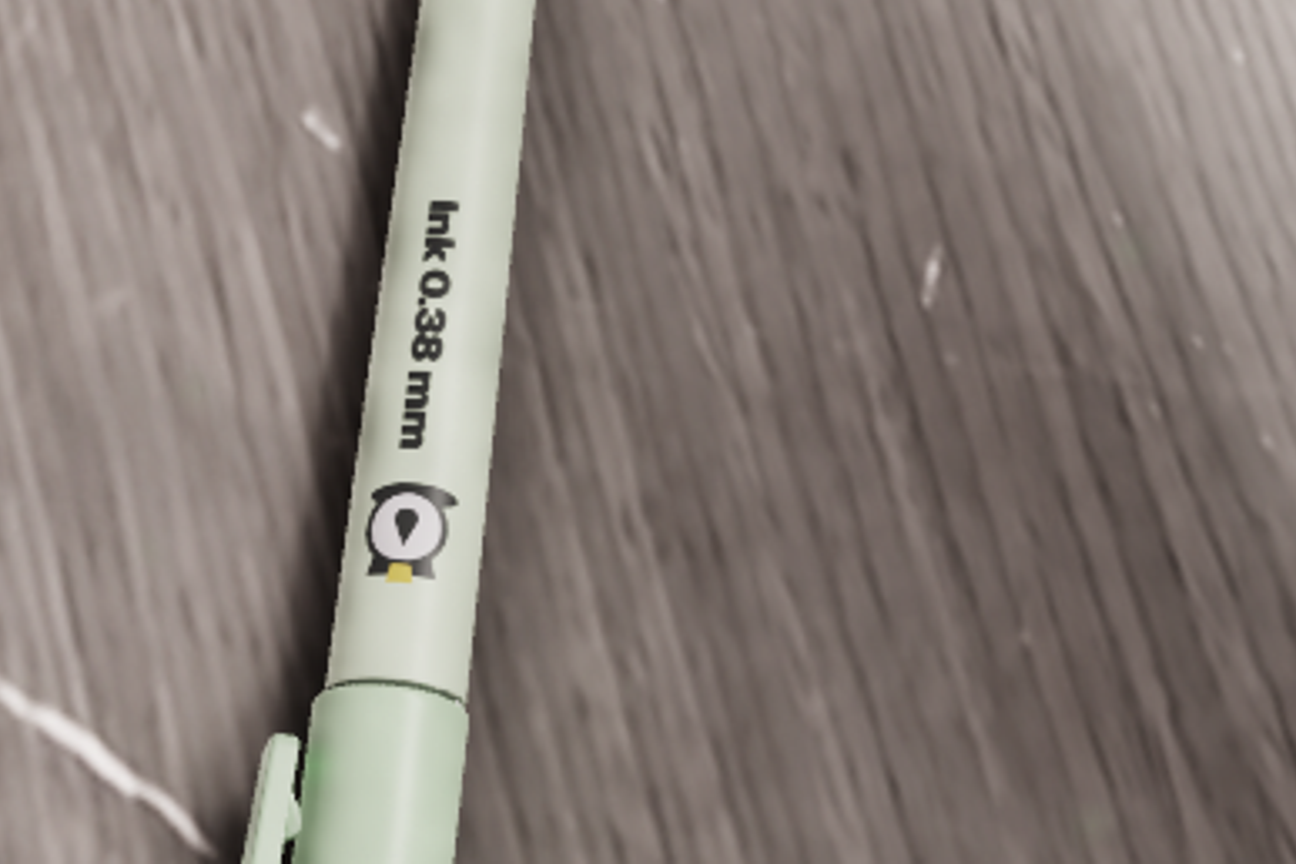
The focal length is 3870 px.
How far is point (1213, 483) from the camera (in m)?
0.353
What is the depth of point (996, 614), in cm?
34.5
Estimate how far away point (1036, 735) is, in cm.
34.2
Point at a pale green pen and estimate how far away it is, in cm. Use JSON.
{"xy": [406, 547], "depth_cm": 32.6}
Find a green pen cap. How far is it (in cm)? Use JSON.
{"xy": [410, 731], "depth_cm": 31.9}
